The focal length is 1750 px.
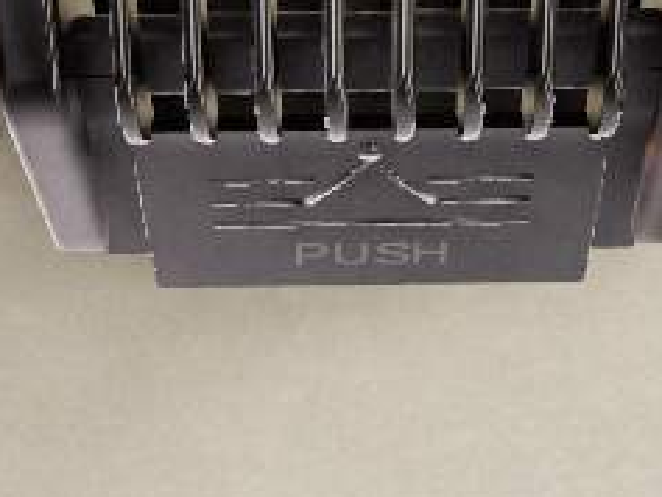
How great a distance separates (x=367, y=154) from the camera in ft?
0.399

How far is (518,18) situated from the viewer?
114mm

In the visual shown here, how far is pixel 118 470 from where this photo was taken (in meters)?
0.180

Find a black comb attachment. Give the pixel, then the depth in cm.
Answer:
(202, 185), 12.5 cm

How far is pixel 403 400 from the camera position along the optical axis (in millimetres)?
170

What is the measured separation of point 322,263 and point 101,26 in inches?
1.12

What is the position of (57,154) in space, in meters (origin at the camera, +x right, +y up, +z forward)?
(-0.019, 0.006, 0.119)

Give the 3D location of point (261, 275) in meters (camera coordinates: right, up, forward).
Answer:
(-0.005, -0.002, 0.135)

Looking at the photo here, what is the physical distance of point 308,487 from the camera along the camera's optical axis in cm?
18.3

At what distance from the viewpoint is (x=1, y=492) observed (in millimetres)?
184

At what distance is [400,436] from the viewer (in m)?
0.175

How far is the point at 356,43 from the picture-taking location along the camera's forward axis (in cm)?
11.4
